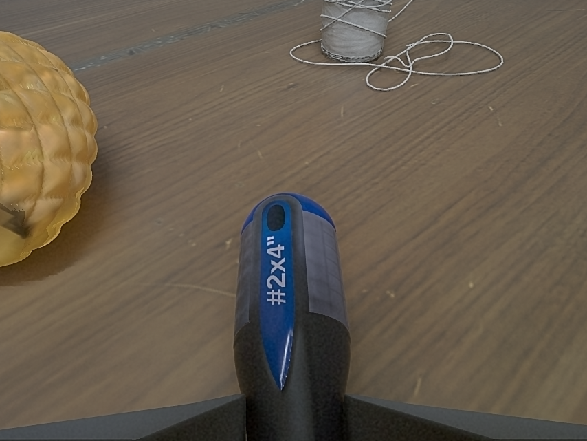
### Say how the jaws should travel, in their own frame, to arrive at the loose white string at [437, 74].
11.1 centimetres right, 14.8 centimetres up and 19.4 centimetres forward.

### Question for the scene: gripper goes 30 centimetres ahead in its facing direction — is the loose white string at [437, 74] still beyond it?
No.

